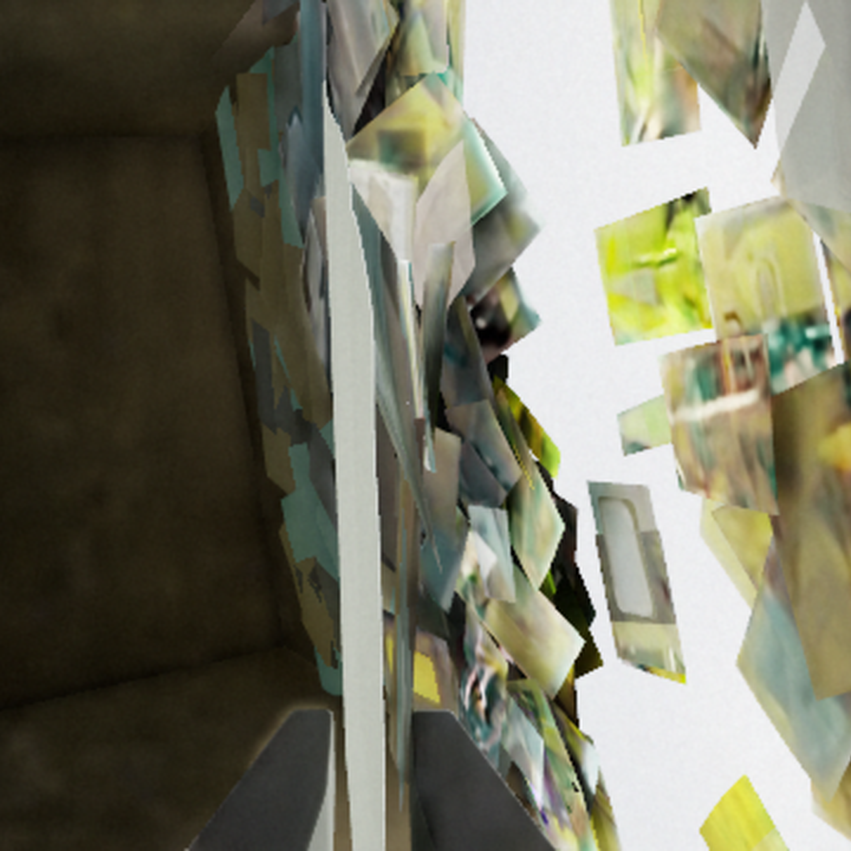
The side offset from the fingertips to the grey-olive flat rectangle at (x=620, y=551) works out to 0.055m to the right.
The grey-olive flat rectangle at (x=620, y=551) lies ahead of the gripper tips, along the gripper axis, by 0.139m.
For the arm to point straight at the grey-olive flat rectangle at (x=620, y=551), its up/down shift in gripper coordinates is 0.058m down.
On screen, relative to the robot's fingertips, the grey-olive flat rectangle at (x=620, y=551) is higher.
